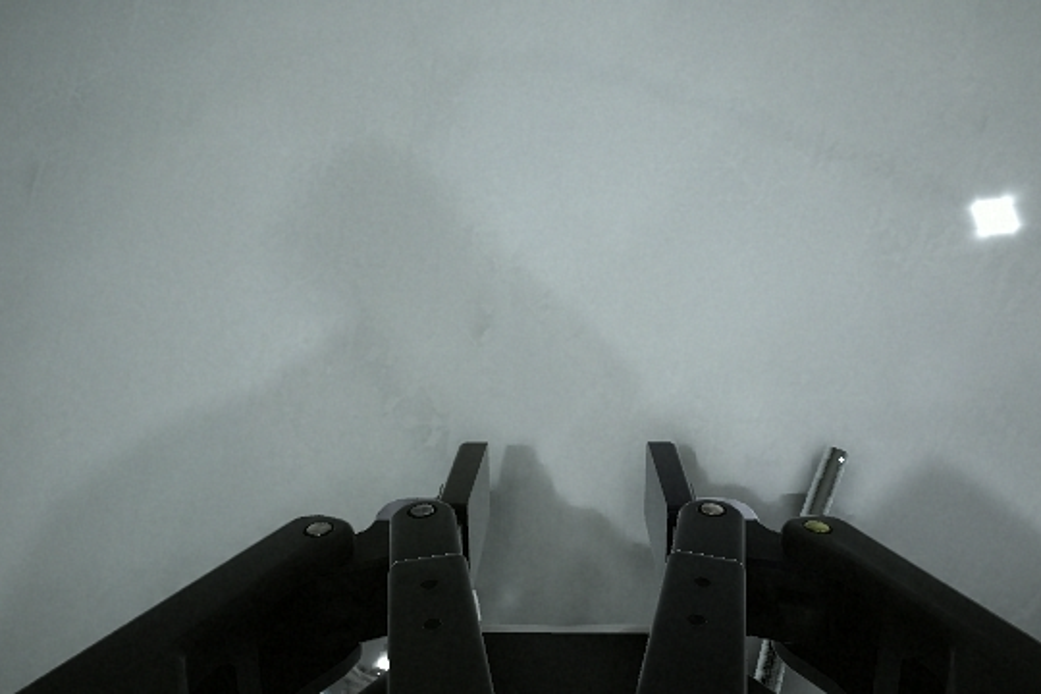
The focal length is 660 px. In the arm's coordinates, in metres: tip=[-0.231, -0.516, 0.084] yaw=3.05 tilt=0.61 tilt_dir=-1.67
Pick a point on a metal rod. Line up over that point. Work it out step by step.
Metal rod: pixel (835, 471)
Going straight down, the gripper lands at: (568, 490)
Error right in the image ≈ 0.075 m
Error up in the image ≈ 0.004 m
Image right, in the arm's axes = (cos(yaw), sin(yaw)) = (cos(3.05), sin(3.05)) = (-0.996, 0.091)
Image up, in the arm's axes = (-sin(yaw), cos(yaw)) = (-0.091, -0.996)
Move = error right * image right + error up * image up = 0.075 * (-0.996, 0.091) + 0.004 * (-0.091, -0.996) = (-0.075, 0.003) m
Goal = tip + move = (-0.231, -0.516) + (-0.075, 0.003) = (-0.306, -0.513) m
Length of the move = sqrt((-0.075)^2 + 0.003^2) = 0.075 m
Lined up before moving (within 0.02 m)? 0.075 >= 0.02, so no
